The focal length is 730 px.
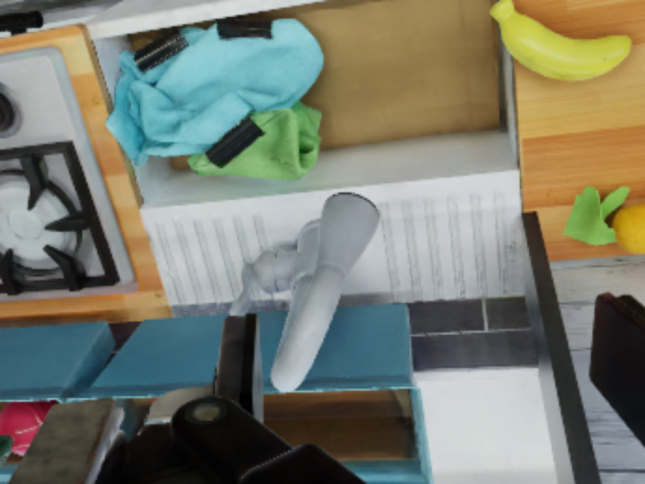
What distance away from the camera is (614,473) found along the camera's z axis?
0.41 metres

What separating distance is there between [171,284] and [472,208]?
0.28m

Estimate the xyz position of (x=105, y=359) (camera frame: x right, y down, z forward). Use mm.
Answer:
(-191, 104, 631)

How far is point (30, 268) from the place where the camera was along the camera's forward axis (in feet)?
2.20

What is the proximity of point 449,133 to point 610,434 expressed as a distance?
326 mm

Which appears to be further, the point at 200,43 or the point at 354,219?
the point at 200,43

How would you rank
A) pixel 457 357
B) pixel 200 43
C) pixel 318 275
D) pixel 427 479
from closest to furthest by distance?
pixel 318 275, pixel 427 479, pixel 457 357, pixel 200 43

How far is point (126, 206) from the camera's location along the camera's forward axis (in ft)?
2.11

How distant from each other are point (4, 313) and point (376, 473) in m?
0.42

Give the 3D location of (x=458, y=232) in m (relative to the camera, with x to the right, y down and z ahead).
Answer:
(0.113, -0.008, 0.612)

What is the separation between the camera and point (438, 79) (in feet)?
2.11

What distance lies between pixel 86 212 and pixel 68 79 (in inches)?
4.40

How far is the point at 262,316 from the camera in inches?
23.93

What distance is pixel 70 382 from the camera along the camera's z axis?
56.5cm

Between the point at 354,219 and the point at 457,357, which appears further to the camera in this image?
the point at 457,357

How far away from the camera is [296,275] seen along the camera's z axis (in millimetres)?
564

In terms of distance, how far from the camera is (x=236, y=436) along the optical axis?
4.27 inches
